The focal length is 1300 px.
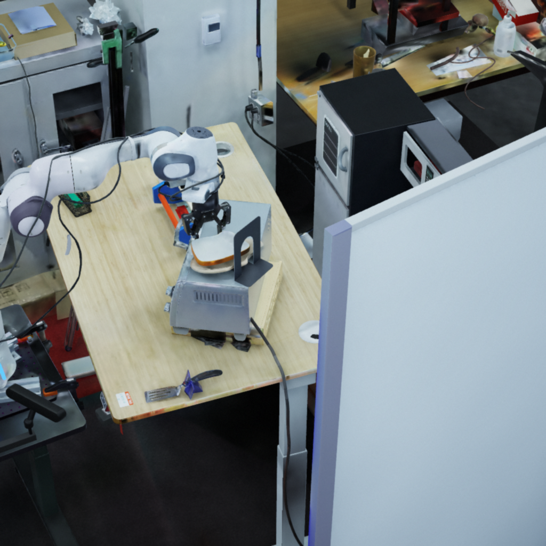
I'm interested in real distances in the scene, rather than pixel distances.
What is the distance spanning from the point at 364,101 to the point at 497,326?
4.122ft

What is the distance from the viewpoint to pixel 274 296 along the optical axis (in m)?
3.81

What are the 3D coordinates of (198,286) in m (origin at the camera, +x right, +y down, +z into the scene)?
(-0.204, 0.037, 3.547)

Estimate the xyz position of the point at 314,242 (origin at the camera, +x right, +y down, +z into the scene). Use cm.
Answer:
(14.8, -11.0, 464.8)

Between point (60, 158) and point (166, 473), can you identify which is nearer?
point (60, 158)

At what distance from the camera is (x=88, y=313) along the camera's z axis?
382.2 centimetres

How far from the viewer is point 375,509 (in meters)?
3.29

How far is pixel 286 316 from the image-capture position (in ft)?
12.47

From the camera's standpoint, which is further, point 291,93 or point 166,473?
point 291,93

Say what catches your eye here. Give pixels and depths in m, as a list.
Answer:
- black bookend (247, 275): 3.560 m

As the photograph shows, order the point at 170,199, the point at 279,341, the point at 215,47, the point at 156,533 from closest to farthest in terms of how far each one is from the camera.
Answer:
the point at 170,199
the point at 279,341
the point at 156,533
the point at 215,47

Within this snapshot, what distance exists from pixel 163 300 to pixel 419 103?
1.06 m

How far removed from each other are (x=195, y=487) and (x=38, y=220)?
148.7 centimetres

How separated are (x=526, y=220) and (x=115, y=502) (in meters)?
2.10

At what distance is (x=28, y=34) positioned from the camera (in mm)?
4679

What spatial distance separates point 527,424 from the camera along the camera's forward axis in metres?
3.54

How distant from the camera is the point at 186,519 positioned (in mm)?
4429

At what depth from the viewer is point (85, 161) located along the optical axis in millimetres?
3397
